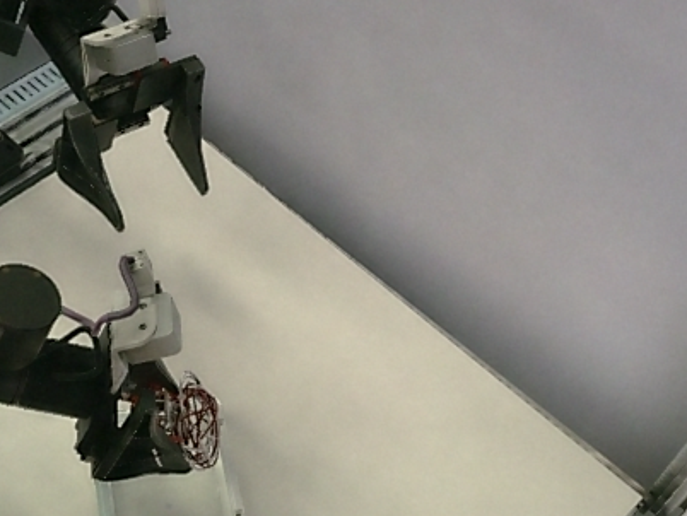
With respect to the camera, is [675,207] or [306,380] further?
[306,380]

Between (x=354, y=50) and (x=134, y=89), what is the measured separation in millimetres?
221

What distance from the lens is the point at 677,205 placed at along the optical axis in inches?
33.47

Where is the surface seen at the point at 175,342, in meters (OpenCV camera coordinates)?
(-0.121, 0.060, 0.756)

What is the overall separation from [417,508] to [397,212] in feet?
1.018

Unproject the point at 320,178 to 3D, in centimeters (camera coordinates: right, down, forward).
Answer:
(-2.6, -8.8, 119.4)

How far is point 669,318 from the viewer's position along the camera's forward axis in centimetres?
92.5

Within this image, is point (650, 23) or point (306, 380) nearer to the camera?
point (650, 23)

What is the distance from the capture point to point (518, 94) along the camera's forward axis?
2.974 ft

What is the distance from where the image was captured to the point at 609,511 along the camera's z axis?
40.04 inches

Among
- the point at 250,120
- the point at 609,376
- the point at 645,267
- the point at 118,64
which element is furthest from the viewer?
the point at 250,120

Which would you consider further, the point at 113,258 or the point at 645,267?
the point at 113,258

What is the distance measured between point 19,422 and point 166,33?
403 millimetres

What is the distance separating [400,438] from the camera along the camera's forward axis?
1042 millimetres

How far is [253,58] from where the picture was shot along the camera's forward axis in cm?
115.8

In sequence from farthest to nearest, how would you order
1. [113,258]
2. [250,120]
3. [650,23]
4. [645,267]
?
1. [250,120]
2. [113,258]
3. [645,267]
4. [650,23]

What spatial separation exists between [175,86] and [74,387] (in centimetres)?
30.7

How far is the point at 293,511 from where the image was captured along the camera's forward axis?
983 mm

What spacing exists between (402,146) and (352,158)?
86 mm

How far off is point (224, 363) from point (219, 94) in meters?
0.346

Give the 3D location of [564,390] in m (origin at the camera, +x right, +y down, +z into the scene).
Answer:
(0.224, 0.134, 1.087)

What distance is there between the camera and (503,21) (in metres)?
0.874

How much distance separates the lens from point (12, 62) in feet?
4.260
